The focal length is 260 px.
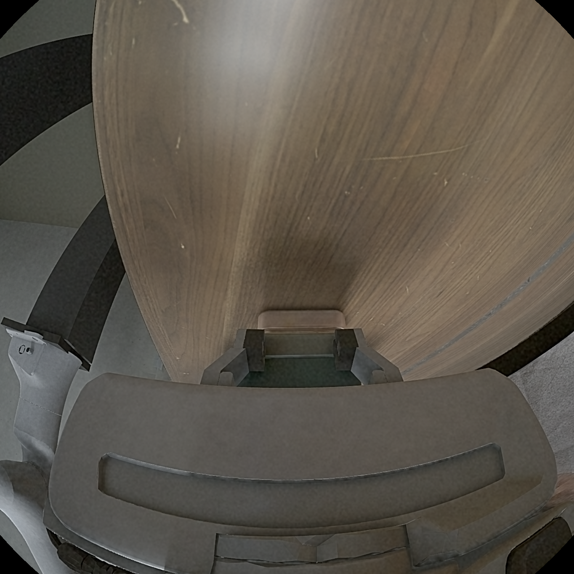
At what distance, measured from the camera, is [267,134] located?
0.436 ft

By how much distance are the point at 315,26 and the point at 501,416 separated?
0.194m

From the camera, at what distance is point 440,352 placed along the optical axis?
0.404 meters

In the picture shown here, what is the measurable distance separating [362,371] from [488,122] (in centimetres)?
17.6

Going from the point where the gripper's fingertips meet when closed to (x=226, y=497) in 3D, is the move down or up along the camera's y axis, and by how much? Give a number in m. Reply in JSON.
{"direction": "down", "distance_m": 0.035}

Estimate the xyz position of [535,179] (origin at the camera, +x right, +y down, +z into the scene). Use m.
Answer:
(0.204, -0.089, 0.132)

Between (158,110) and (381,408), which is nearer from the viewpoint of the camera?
(381,408)

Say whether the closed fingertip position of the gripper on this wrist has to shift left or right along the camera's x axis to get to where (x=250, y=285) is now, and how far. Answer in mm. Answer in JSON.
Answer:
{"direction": "left", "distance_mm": 42}

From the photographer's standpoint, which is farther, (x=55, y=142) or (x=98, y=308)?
(x=55, y=142)

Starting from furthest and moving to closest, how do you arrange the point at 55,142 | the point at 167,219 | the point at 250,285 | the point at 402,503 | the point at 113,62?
the point at 55,142 > the point at 250,285 > the point at 167,219 > the point at 113,62 > the point at 402,503

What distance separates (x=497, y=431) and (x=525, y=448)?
15 millimetres

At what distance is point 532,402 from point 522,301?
261mm

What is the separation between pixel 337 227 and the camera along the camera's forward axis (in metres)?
0.190

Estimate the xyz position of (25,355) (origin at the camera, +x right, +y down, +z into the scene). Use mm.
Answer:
(-559, 146, 345)

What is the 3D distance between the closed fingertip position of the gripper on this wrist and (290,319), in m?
0.125

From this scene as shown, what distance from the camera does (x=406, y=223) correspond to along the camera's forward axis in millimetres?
184

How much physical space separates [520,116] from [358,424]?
0.210 meters

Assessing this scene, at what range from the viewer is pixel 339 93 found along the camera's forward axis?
0.368 ft

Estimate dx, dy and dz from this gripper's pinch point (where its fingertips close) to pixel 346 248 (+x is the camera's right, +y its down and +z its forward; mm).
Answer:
(41, -60, 61)

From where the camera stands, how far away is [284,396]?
0.298ft

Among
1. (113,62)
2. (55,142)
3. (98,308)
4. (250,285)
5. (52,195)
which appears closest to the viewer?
(113,62)

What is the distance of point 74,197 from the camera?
3.402 feet

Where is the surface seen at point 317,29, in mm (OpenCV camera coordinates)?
(15, -126, 83)

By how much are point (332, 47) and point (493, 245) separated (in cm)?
22.1

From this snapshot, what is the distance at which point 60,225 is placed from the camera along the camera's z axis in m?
1.178

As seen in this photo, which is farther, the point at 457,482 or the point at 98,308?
the point at 98,308

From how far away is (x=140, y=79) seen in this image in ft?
0.317
